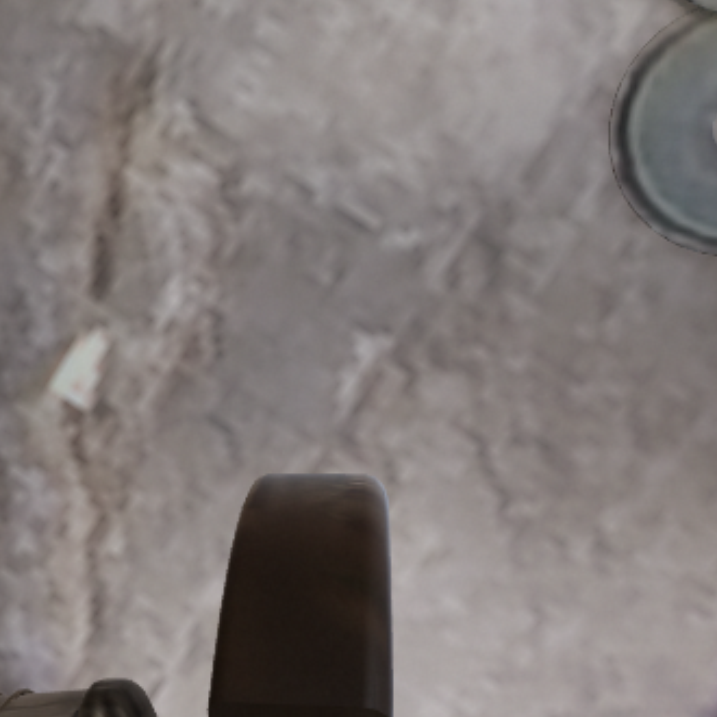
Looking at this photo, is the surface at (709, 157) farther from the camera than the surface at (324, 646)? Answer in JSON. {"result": true}
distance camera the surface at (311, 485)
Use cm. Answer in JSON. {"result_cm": 13.5}
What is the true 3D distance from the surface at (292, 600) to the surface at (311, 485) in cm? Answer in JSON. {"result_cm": 2.7}
